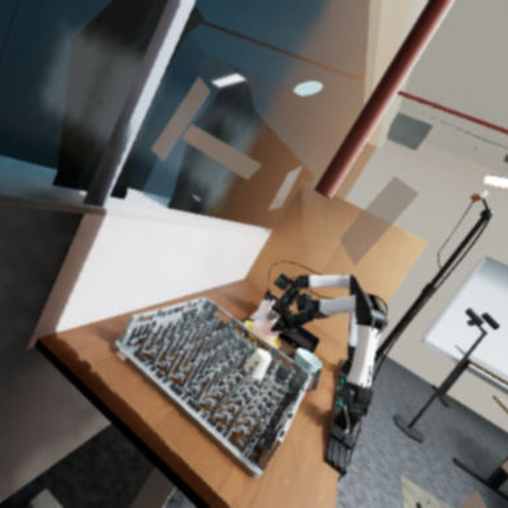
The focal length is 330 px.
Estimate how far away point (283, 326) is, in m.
1.43
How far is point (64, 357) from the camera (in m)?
0.81
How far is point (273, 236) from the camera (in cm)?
225.3
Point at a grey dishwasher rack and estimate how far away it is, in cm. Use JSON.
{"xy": [131, 332], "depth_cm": 98.1}
